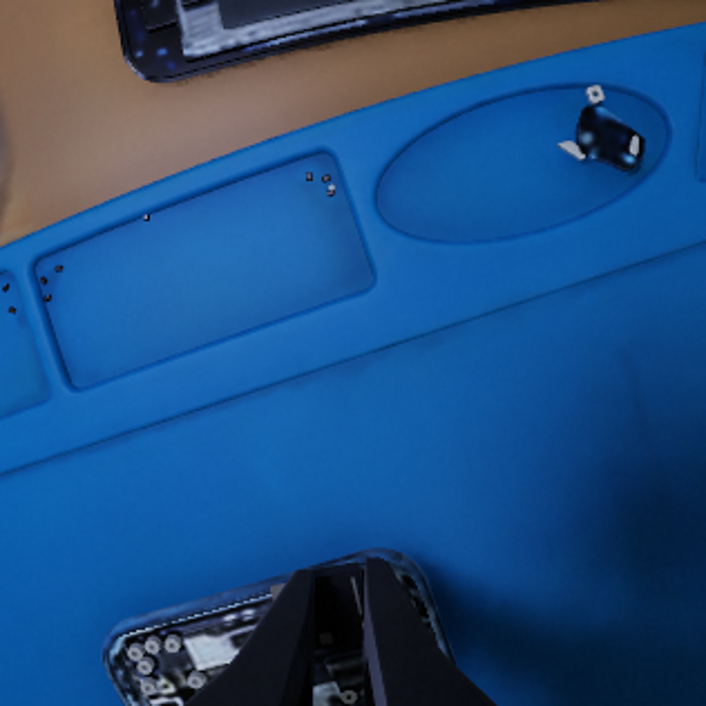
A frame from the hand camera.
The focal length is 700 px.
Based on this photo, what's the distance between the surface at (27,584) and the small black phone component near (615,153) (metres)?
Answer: 0.141 metres
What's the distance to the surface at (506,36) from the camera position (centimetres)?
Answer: 11.9 centimetres
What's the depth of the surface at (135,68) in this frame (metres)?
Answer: 0.118 metres
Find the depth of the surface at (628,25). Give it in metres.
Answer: 0.119 metres
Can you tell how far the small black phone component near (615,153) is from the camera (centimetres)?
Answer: 11.6 centimetres
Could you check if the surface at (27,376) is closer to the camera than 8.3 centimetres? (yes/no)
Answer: No
